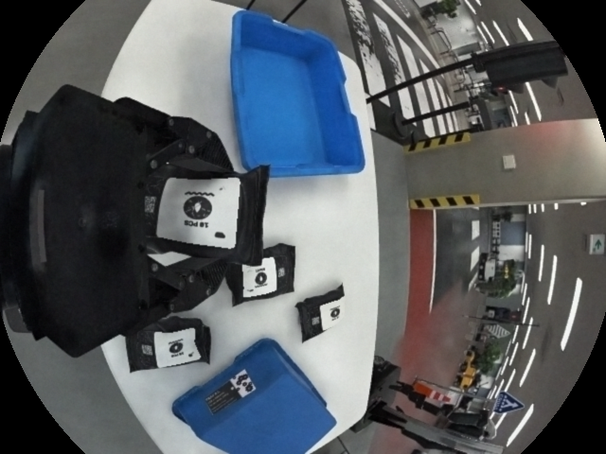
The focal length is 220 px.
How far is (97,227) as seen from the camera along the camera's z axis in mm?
45

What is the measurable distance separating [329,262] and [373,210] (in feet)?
0.630

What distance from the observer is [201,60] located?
0.879 ft

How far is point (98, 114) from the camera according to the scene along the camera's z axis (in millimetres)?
39

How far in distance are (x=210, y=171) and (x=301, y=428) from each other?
1.490ft

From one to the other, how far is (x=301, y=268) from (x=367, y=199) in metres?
0.249

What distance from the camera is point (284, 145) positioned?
36.8cm

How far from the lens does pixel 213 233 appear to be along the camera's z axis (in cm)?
15.3

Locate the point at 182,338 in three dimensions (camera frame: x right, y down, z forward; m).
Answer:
(-0.160, 0.147, 0.230)

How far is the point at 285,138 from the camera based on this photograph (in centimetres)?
37.0

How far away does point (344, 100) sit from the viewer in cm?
37.1

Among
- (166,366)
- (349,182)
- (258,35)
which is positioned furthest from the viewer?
(349,182)

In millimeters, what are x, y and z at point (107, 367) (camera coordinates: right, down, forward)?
(-995, 716, 607)

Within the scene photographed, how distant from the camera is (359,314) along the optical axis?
0.493 m

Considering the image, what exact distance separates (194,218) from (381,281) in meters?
1.971

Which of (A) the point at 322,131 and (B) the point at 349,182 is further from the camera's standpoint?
(B) the point at 349,182

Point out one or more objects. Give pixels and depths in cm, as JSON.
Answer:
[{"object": "black packet", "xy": [174, 330], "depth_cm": 22.4}, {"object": "blue bin", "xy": [286, 399], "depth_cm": 27.0}]
